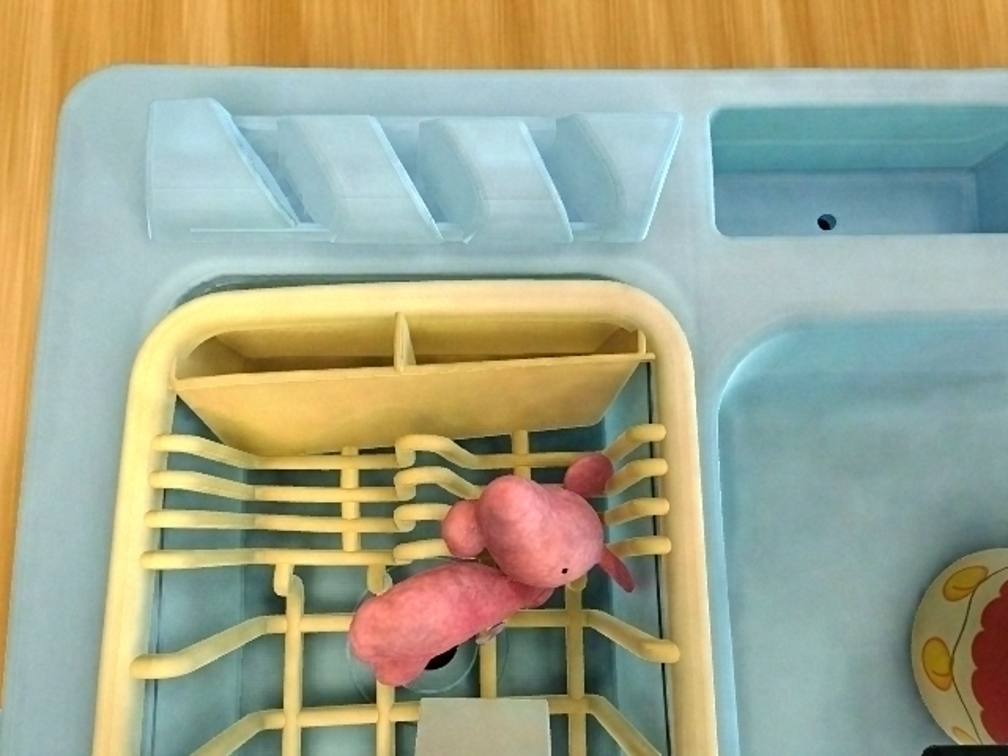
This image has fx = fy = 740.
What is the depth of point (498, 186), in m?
0.164
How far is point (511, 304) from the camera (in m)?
0.172
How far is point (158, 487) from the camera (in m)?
0.165
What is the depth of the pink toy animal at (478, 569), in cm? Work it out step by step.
Actual size ≈ 6.3 cm
Edge pixels: (351, 622), (599, 520)
Size in the image = √((599 − 351)² + (622 − 520)²) = 268 px
Depth = focal length × actual size ÷ size in the image = 740 × 6.3 ÷ 268 = 17.4 cm
